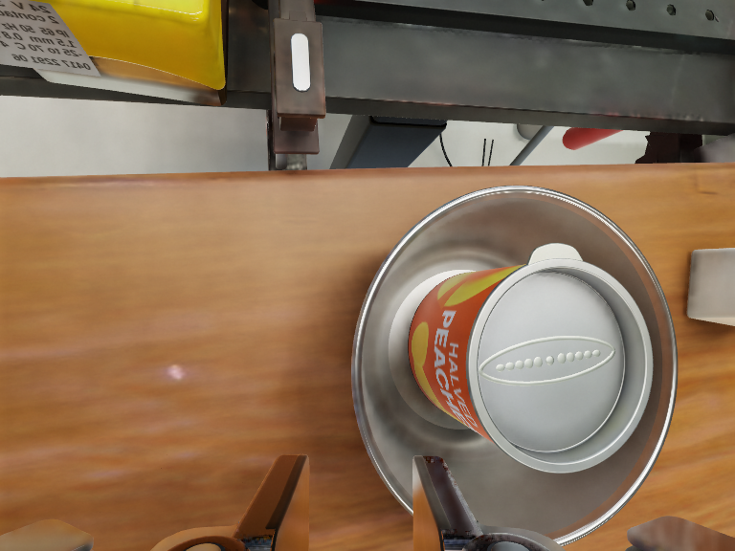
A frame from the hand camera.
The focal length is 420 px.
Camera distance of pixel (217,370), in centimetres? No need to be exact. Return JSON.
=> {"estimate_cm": 16}
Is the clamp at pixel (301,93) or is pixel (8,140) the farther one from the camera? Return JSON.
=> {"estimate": "pixel (8,140)"}
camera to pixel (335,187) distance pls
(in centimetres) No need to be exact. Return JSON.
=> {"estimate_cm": 18}
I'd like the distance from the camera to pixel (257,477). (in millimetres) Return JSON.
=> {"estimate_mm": 164}
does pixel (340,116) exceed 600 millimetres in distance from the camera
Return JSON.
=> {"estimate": true}
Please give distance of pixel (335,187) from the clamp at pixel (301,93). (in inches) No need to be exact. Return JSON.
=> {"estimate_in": 2}
